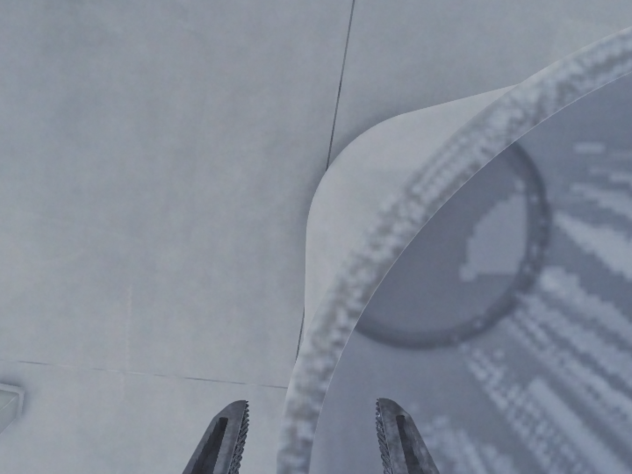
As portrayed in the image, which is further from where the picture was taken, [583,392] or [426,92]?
[426,92]

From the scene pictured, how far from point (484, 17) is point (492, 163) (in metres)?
0.103

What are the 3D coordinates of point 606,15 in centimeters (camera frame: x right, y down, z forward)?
(20.7, -15.9, 31.6)

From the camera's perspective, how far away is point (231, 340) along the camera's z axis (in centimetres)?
36.1

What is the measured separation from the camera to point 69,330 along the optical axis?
0.350 m

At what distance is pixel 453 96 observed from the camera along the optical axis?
323mm

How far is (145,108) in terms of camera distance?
0.312 m

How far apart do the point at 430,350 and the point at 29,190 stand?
32.5 cm

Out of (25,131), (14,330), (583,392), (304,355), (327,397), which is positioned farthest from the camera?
(14,330)

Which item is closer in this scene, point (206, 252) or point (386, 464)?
point (386, 464)

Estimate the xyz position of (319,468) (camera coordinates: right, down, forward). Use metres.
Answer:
(0.001, 0.077, 0.151)

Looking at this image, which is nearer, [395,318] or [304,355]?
[304,355]

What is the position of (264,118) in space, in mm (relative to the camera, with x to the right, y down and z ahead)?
(-37, -85, 319)

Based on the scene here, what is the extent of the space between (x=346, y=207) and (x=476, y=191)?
0.203m

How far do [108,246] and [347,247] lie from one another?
0.859ft

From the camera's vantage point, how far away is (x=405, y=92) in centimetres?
32.1

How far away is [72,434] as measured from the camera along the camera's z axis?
0.373 m

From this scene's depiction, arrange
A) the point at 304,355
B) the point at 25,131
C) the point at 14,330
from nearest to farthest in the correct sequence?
1. the point at 304,355
2. the point at 25,131
3. the point at 14,330

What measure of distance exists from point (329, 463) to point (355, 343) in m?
0.163

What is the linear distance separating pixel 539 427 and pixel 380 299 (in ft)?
0.441

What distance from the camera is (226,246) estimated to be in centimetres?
34.1

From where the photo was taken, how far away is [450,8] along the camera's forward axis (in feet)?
1.011

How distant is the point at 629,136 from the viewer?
0.710ft
